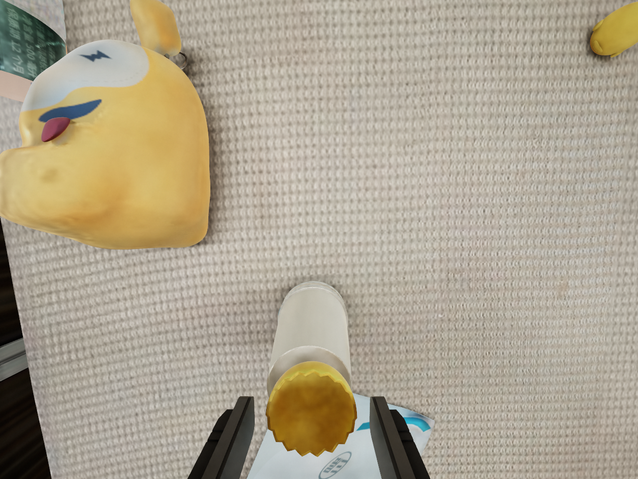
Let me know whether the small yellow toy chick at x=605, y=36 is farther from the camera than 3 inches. Yes
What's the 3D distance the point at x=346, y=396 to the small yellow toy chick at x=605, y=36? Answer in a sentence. The direct distance between the point at x=346, y=396 and the small yellow toy chick at x=605, y=36 works out to 15.3 inches.
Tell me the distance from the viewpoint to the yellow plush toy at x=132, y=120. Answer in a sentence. The estimated depth of the yellow plush toy at x=132, y=120 from the camera is 5.1 inches.
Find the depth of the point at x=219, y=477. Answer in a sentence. The estimated depth of the point at x=219, y=477 from the camera is 2.9 inches.
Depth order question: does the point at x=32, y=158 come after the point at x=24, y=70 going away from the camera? No
